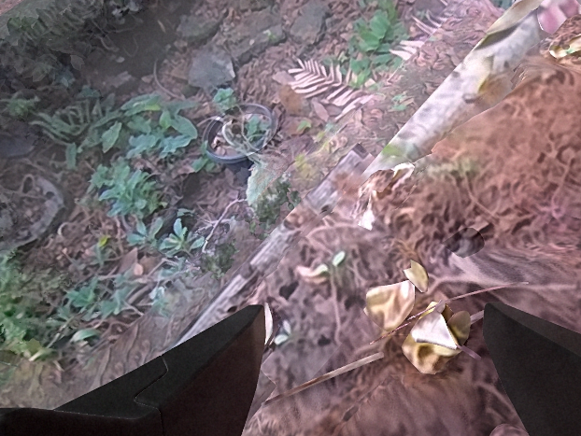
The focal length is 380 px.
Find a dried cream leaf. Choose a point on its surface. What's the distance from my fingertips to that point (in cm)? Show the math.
Where the fingertips would meet: pixel (374, 322), depth ≈ 10.6 cm
Dried cream leaf: pixel (384, 309), depth ≈ 25.0 cm
Ahead = object depth - fingertip depth = 25.0 - 10.6 = 14.4 cm
Right of the fingertips ≈ 2.0 cm
Down from the fingertips ≈ 3.6 cm
Total distance = sqrt(ahead^2 + right^2 + down^2) = sqrt(14.4^2 + 2.0^2 + 3.6^2) = 15.0 cm
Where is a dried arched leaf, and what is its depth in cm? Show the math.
Location: (373, 209)
Edges: (359, 225), (406, 162)
Span in pixels = sqrt((406 - 359)^2 + (225 - 162)^2) = 79 px
Physical span ≈ 6.1 cm
Distance from the camera = focal length * physical span / span in pixels = 380 * 6.1 / 79 = 29.3 cm
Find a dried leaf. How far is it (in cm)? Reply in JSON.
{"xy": [419, 282], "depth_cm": 25.1}
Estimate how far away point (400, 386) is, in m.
0.21
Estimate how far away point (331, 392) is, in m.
0.22
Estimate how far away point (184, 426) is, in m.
0.06
